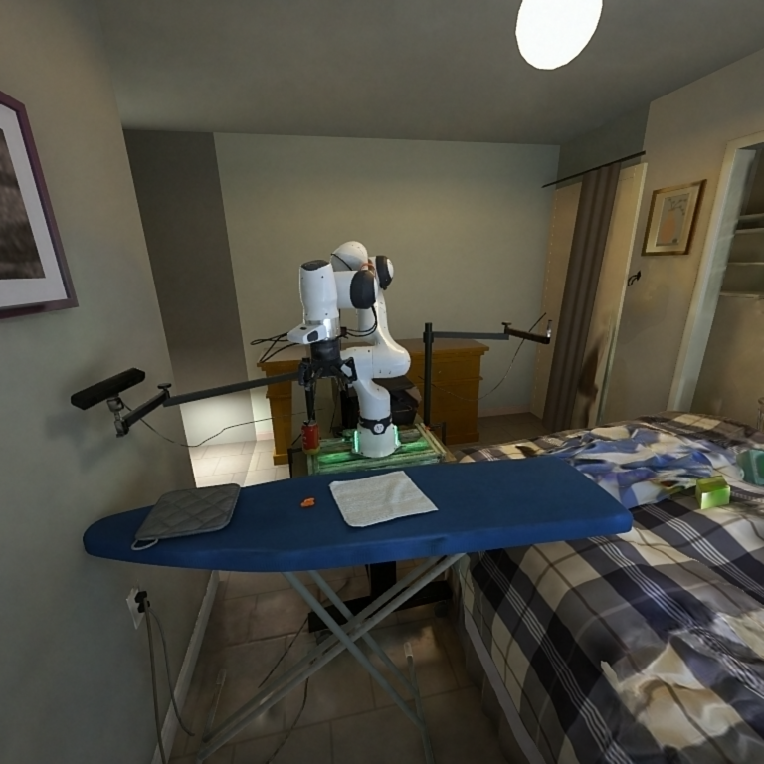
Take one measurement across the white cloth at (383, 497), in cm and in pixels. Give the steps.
True size ~ 23.3 cm
Edges: (338, 505), (421, 491)
Apparent size = sqrt((421 - 338)**2 + (505 - 491)**2) = 84 px
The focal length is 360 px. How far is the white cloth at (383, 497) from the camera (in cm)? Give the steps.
Depth = focal length * true size / apparent size = 360 * 23.3 / 84 = 99.9 cm
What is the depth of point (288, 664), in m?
1.458
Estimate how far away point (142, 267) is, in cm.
132.1
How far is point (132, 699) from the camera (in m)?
1.034
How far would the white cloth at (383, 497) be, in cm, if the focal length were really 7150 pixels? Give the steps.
Depth = focal length * true size / apparent size = 7150 * 23.3 / 84 = 1983.3 cm
